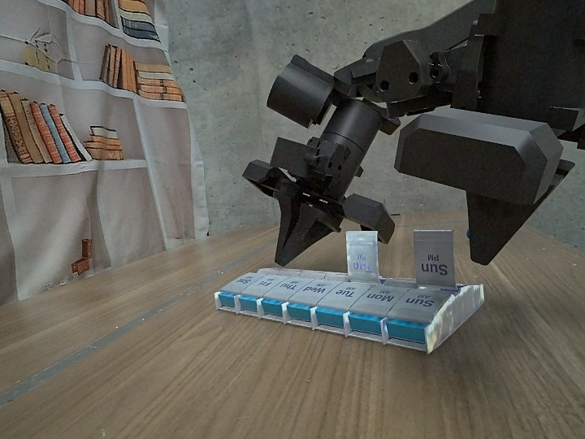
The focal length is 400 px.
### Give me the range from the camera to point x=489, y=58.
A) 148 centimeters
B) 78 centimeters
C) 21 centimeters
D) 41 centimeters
C) 21 centimeters

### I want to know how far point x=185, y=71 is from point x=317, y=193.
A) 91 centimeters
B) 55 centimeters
A) 91 centimeters

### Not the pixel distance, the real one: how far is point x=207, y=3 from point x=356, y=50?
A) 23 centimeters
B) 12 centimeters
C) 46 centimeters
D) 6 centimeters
C) 46 centimeters

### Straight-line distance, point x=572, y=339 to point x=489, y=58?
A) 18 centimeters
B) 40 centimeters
A) 18 centimeters

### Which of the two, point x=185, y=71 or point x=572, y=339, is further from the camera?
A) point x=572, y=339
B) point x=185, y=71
B) point x=185, y=71

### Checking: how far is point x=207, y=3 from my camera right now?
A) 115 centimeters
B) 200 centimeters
A) 115 centimeters

